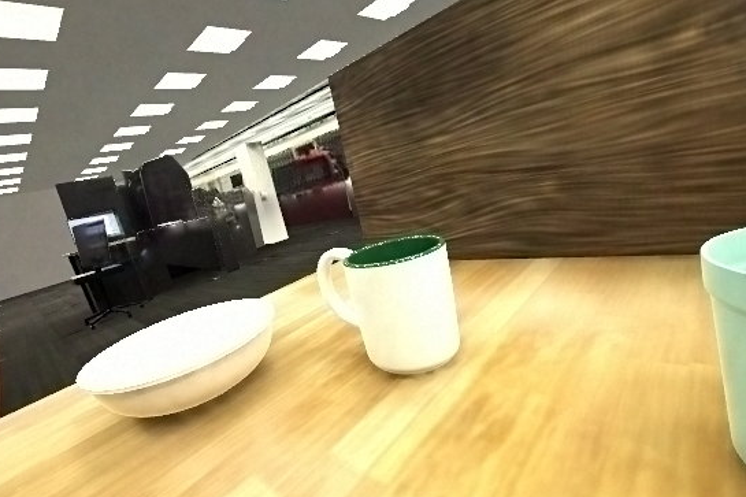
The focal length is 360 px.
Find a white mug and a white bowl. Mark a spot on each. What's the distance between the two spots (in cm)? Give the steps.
White mug: pixel (420, 288), depth ≈ 22.6 cm
White bowl: pixel (195, 368), depth ≈ 23.3 cm
Difference across the image ≈ 15.6 cm
Depth difference = 23.3 − 22.6 = 0.7 cm
Straight-line distance = √(difference across the image² + depth difference²) = √(15.6² + 0.7²) = 15.6 cm
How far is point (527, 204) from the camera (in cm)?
39.8
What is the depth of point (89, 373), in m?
0.278
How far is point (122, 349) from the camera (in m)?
0.325
